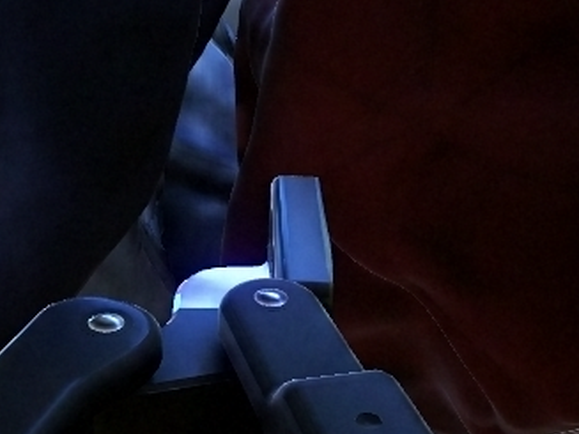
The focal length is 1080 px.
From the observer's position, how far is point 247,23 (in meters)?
0.241

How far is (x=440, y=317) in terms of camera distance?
19.7cm

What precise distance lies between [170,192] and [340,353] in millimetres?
163

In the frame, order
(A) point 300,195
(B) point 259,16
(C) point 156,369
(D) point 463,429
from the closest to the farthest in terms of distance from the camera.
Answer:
(C) point 156,369, (A) point 300,195, (B) point 259,16, (D) point 463,429

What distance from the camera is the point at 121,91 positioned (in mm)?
179

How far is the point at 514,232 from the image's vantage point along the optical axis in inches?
7.27

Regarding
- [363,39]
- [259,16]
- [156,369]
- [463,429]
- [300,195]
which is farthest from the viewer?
[463,429]

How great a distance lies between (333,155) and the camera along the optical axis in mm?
180

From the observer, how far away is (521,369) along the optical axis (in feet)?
0.637

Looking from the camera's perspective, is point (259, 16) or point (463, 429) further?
point (463, 429)

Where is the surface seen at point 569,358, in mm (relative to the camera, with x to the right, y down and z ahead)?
(49, 25, 192)

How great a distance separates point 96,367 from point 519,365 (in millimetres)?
104

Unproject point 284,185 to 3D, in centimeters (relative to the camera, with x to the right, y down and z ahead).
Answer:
(-0.1, -0.5, 16.0)

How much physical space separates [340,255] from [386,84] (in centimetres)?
3.6

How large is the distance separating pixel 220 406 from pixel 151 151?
8.3 cm

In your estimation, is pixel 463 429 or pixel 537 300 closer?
pixel 537 300

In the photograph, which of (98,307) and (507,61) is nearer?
(98,307)

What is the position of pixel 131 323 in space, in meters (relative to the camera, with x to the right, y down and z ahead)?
(-0.017, 0.012, 0.118)

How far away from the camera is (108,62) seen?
17.5cm

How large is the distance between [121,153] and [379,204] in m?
0.045

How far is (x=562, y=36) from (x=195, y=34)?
0.064 meters

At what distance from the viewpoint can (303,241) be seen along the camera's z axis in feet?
0.468

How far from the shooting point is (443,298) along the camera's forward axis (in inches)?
7.54
